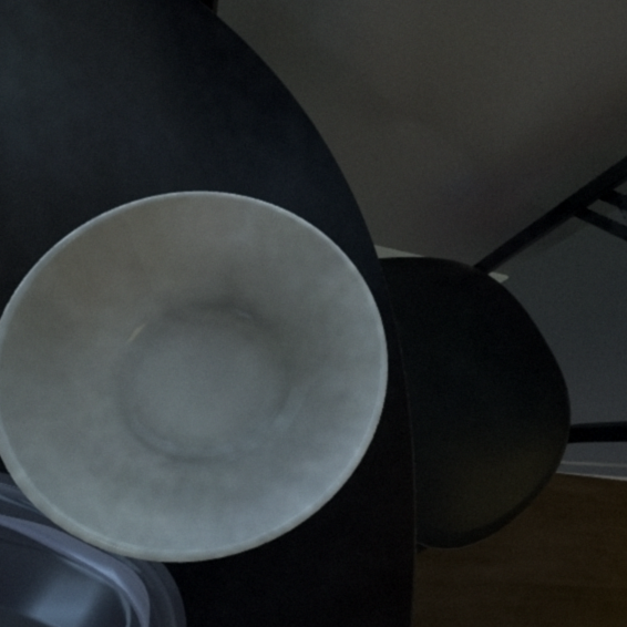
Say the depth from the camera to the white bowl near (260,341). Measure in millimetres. about 225 millimetres
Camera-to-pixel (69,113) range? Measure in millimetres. about 263 millimetres
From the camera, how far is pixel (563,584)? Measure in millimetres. about 962 millimetres
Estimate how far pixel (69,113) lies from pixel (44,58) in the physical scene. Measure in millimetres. about 65 millimetres
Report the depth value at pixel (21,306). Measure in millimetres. about 135 millimetres
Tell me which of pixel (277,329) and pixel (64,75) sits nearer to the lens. pixel (277,329)
